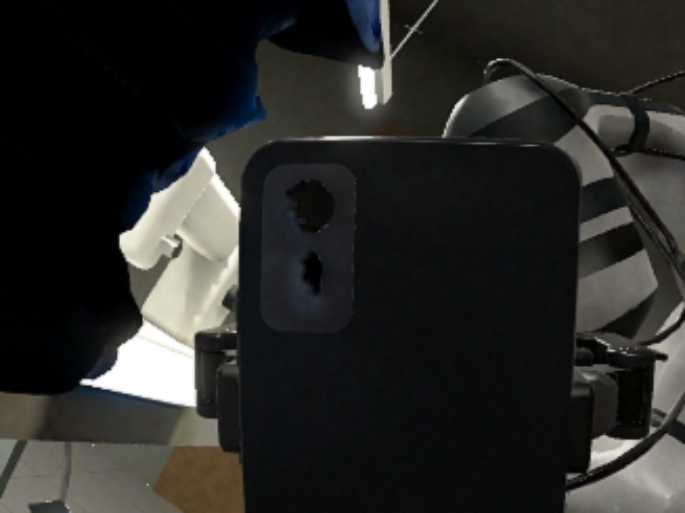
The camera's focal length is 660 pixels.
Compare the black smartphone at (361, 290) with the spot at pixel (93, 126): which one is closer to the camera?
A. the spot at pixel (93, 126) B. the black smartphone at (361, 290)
B.
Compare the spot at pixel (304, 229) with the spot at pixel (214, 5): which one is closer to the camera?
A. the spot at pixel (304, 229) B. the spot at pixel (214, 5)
A.
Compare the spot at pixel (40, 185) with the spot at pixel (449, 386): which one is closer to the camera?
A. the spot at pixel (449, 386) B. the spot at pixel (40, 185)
A.
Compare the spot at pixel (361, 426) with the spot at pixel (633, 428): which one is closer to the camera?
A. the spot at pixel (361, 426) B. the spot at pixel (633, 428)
A.
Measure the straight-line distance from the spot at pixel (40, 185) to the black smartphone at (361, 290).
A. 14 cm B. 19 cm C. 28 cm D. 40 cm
A.
